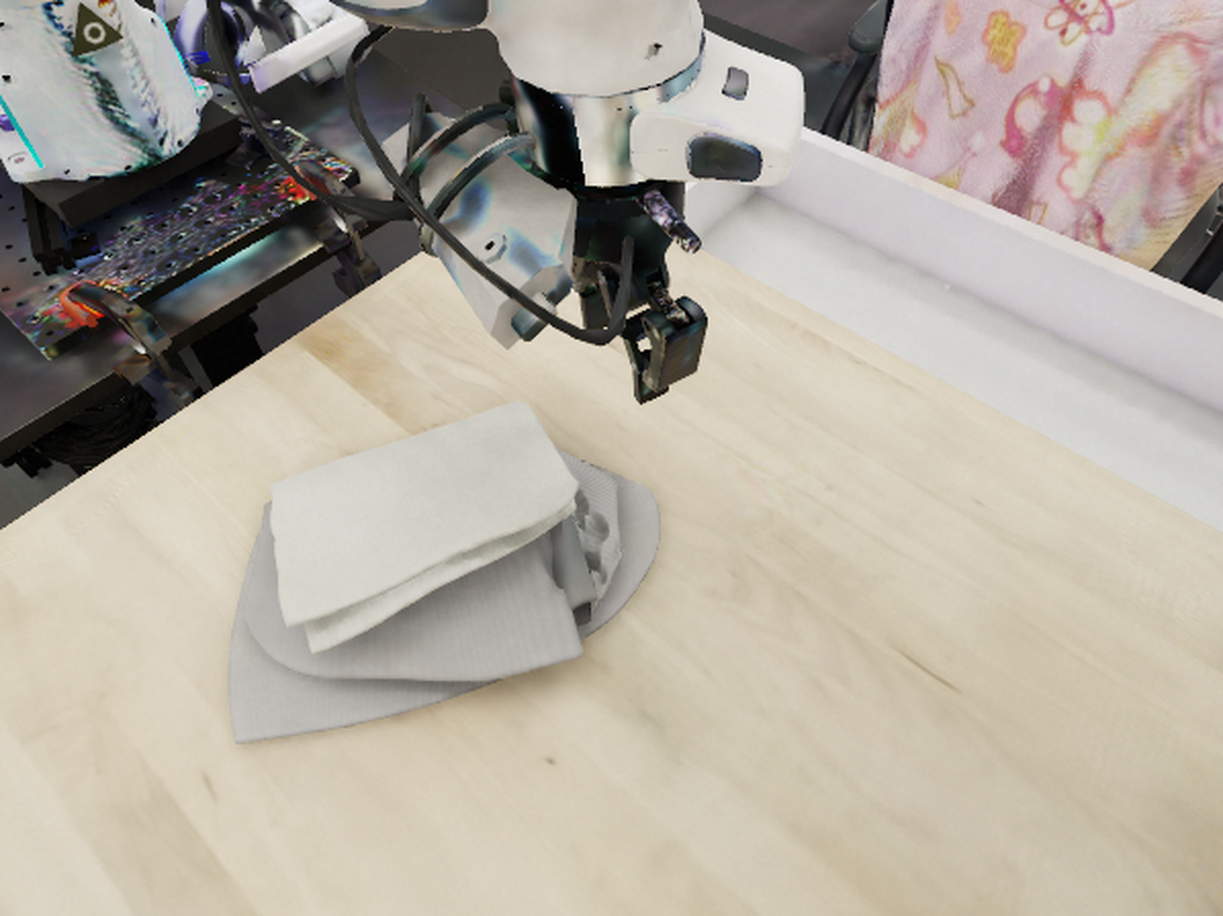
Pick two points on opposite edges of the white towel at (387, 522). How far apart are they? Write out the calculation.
True size ≈ 18.6 cm
Opposite edges: (278, 577), (549, 441)
Apparent size = √((549 - 278)² + (577 - 441)²) = 303 px
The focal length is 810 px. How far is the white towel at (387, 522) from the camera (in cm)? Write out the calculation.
Distance = focal length · true size / apparent size = 810 · 18.6 / 303 = 49.7 cm
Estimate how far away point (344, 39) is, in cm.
84.5
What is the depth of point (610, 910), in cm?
42.5
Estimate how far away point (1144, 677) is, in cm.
50.8
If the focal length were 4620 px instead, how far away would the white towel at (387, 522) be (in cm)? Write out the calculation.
Distance = focal length · true size / apparent size = 4620 · 18.6 / 303 = 283.6 cm
